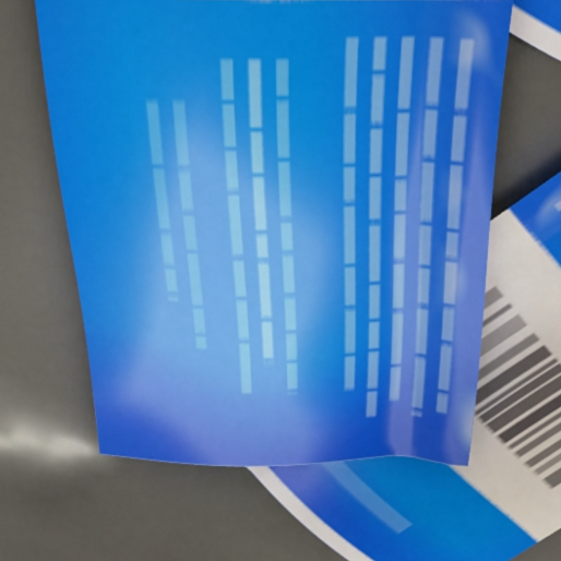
Judging by eye, pixel (100, 369) is 11.4 centimeters from the camera.
Seen from the camera, pixel (192, 331) lies at a depth of 11.1 centimeters.
From the viewpoint of this photo, pixel (351, 177) is 10.0 centimeters away.
